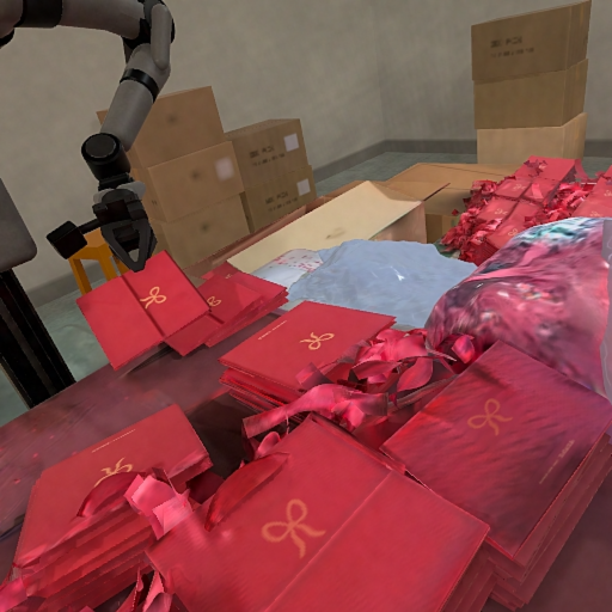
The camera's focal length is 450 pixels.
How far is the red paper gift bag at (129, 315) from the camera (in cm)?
57.2
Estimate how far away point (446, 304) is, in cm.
46.6
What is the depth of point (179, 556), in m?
0.26
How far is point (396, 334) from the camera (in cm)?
40.8
